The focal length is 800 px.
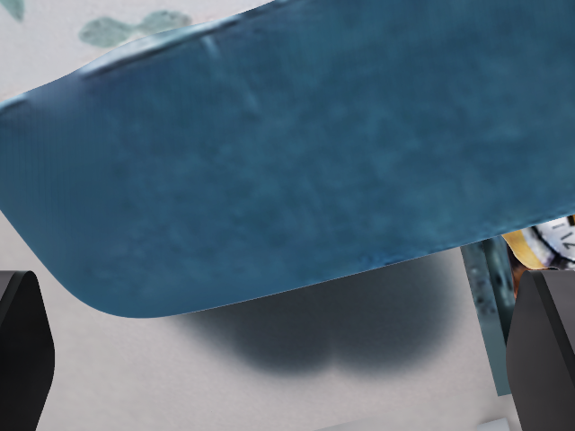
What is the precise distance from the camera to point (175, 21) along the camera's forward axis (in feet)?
1.288

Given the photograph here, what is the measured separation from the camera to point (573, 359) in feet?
0.322

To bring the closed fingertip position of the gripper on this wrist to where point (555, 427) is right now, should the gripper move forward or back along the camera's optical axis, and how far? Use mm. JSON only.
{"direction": "back", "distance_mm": 21}

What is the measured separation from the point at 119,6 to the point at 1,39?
6.4 cm

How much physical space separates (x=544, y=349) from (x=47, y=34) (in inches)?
13.69

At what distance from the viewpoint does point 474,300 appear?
106.1 centimetres

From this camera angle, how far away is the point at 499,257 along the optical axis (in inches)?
45.03

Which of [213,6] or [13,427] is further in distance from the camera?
[213,6]

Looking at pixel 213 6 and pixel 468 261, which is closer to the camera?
pixel 213 6

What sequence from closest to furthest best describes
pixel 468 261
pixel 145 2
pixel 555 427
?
pixel 555 427 → pixel 145 2 → pixel 468 261

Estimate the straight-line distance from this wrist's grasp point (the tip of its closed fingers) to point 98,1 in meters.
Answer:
0.304

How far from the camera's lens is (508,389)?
1.158 meters

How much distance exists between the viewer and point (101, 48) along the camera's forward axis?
402 millimetres

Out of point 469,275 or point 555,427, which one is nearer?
point 555,427

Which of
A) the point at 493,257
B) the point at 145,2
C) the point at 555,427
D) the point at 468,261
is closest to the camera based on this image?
the point at 555,427

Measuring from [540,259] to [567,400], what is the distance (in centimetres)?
96.7

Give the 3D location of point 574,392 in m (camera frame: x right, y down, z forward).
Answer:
(0.034, 0.021, 0.094)

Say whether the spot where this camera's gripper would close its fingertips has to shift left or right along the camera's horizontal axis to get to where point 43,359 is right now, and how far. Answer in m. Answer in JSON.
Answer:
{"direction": "left", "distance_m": 0.036}

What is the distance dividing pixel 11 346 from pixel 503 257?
3.588ft

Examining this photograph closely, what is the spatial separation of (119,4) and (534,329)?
32.4 cm

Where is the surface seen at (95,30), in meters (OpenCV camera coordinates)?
(-0.095, -0.092, 0.396)

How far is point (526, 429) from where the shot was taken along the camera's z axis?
11.5 cm

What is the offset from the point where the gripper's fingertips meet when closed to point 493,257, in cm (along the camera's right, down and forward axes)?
(29.9, 4.6, 102.1)

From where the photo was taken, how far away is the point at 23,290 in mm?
113

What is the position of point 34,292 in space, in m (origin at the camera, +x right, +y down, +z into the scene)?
(-0.037, 0.011, 0.117)

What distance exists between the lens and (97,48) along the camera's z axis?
1.319 feet
